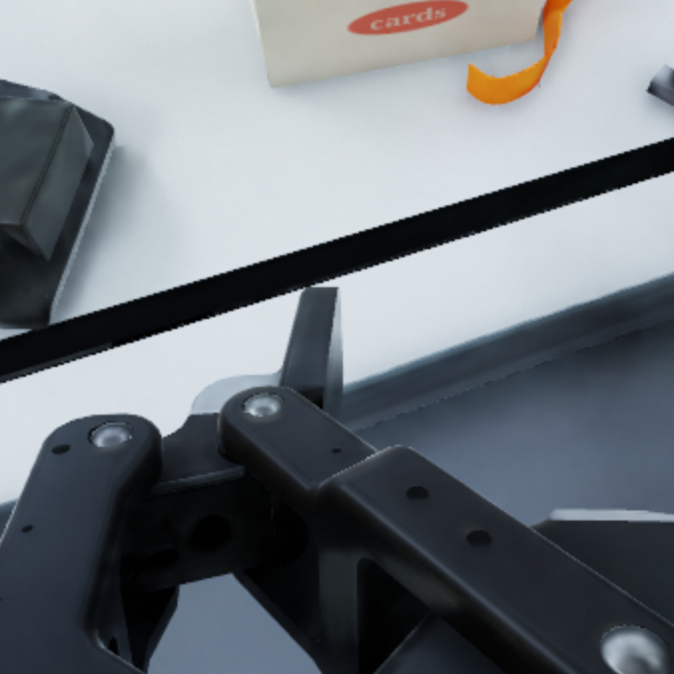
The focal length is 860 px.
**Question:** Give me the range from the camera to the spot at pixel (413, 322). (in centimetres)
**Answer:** 34cm.

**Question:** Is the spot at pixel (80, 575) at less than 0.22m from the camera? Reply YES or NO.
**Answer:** YES.

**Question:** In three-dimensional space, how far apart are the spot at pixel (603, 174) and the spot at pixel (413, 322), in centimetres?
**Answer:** 13cm.

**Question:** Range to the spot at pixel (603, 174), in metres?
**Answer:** 0.39m.

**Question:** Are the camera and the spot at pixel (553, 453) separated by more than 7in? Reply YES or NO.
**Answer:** YES.

